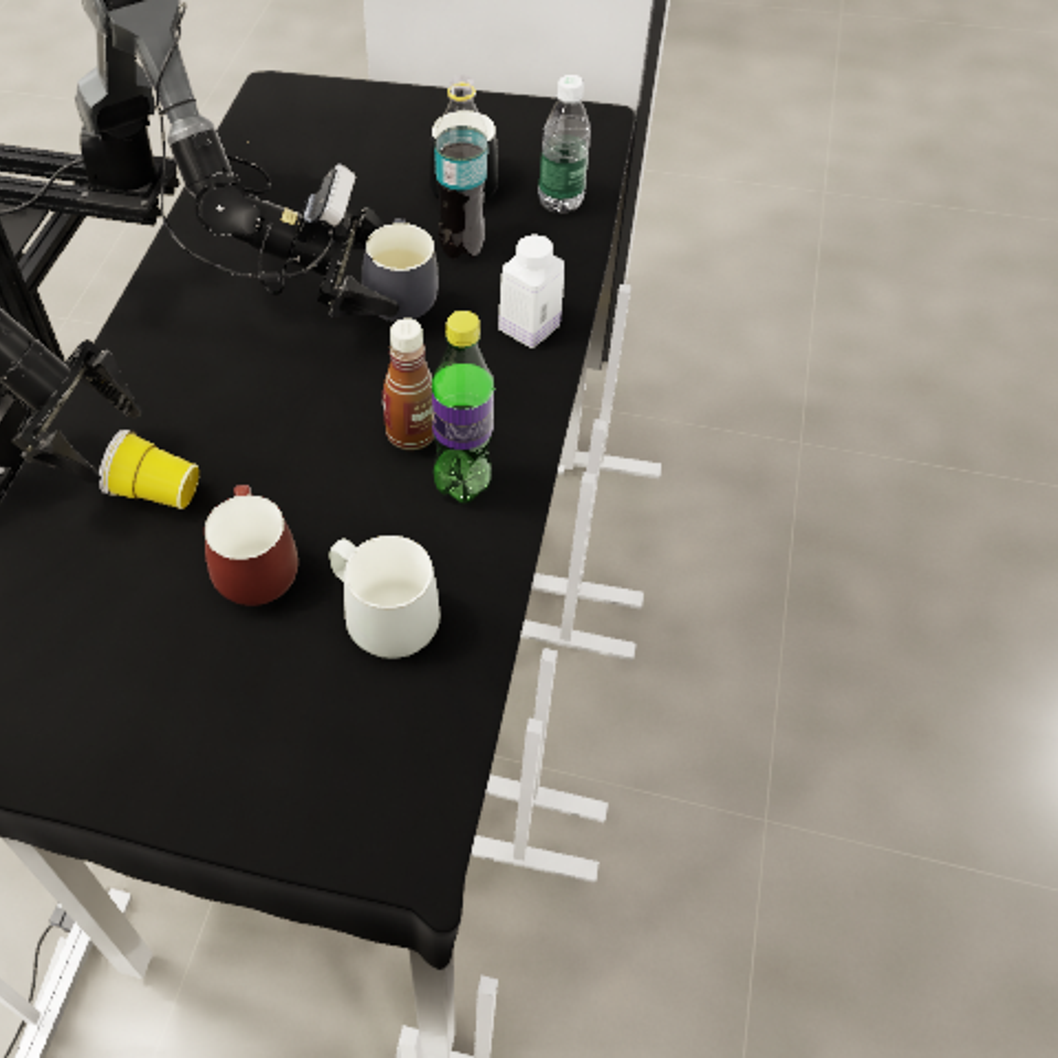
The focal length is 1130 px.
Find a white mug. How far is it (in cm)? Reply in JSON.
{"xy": [389, 580], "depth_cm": 115.6}
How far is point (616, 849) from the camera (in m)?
1.750
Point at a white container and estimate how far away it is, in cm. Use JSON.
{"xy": [530, 311], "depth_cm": 131.4}
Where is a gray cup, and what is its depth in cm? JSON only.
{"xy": [415, 281], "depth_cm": 130.7}
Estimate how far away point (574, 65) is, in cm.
162.2
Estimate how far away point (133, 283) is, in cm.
147.1
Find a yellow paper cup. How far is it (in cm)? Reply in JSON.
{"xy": [153, 472], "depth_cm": 120.4}
